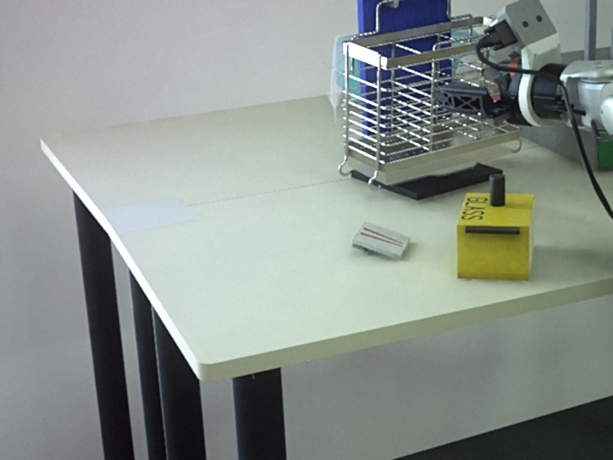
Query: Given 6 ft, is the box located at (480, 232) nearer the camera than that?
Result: yes
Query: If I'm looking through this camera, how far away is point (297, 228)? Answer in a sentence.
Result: Its depth is about 4 ft.
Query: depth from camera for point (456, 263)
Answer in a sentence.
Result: The camera is 4 ft from point (456, 263).
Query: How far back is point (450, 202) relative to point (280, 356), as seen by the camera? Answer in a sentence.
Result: Point (450, 202) is 1 ft farther back.
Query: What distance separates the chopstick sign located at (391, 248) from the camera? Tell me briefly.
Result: Roughly 4 ft from the viewpoint.
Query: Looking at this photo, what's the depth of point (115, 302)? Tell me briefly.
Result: Estimated at 6 ft.
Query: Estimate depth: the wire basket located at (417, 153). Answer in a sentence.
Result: The camera is 5 ft from the wire basket located at (417, 153).
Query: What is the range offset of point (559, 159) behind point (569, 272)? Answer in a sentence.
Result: The gap is 1 ft.
